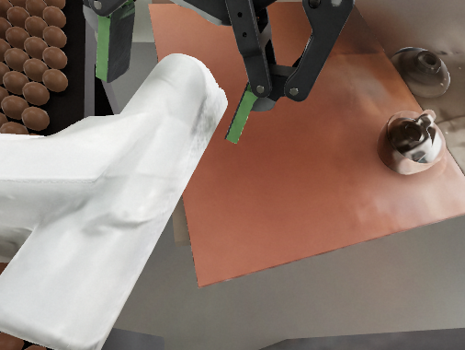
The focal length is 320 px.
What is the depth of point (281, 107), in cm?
62.8
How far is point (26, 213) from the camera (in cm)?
15.9
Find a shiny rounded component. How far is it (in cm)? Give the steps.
Position in the image: (422, 136)
Edge pixels: (377, 152), (440, 131)
Apparent span = √((440 − 377)² + (152 − 131)²) = 66 px
Actual span ≈ 12.4 cm
Depth = focal length × actual span / apparent span = 320 × 12.4 / 66 = 60.1 cm
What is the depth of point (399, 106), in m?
0.686
